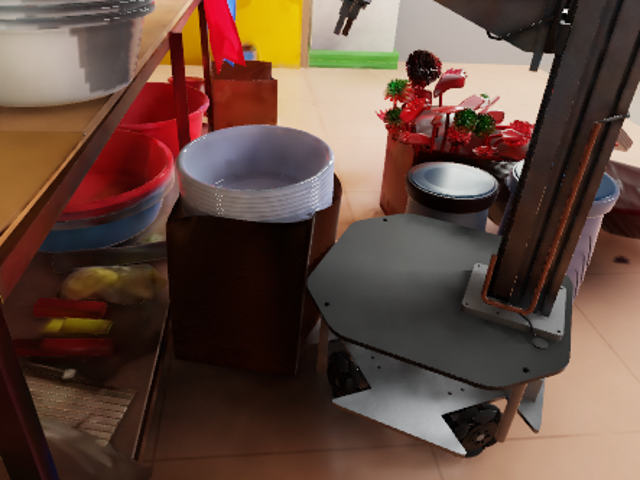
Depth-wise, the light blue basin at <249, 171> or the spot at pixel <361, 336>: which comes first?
the spot at pixel <361, 336>
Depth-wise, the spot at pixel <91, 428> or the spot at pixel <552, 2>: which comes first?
the spot at pixel <552, 2>
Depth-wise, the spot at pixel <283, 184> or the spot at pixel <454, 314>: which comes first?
the spot at pixel <454, 314>
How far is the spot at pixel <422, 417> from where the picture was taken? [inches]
41.4 inches
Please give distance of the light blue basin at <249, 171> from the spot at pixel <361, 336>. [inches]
23.7 inches
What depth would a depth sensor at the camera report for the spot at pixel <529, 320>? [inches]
39.0 inches
